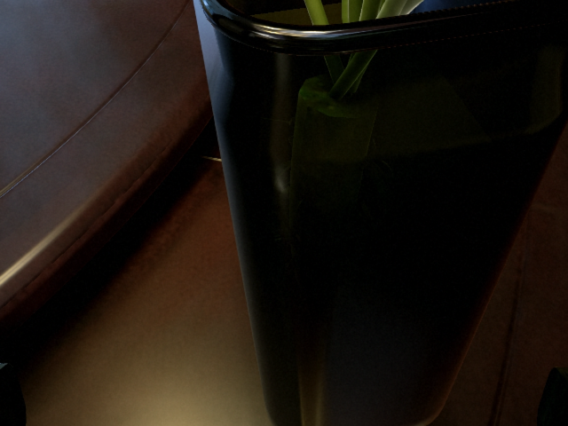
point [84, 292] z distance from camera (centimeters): 26
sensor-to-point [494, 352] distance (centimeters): 23
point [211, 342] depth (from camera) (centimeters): 24
